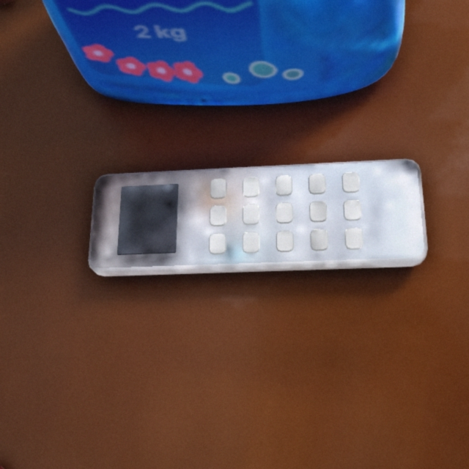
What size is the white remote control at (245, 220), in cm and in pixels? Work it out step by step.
Physical size ≈ 13.5 cm
Edge pixels: (90, 228), (424, 211)
Size in pixels = sqrt((424 - 90)^2 + (228 - 211)^2) = 334 px
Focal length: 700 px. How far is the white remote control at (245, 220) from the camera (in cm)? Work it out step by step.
Depth = focal length * physical size / size in pixels = 700 * 13.5 / 334 = 28.3 cm
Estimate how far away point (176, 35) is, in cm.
27.7
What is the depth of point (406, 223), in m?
0.272
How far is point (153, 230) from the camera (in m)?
0.285
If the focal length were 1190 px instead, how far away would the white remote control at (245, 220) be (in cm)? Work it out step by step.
Depth = focal length * physical size / size in pixels = 1190 * 13.5 / 334 = 48.1 cm
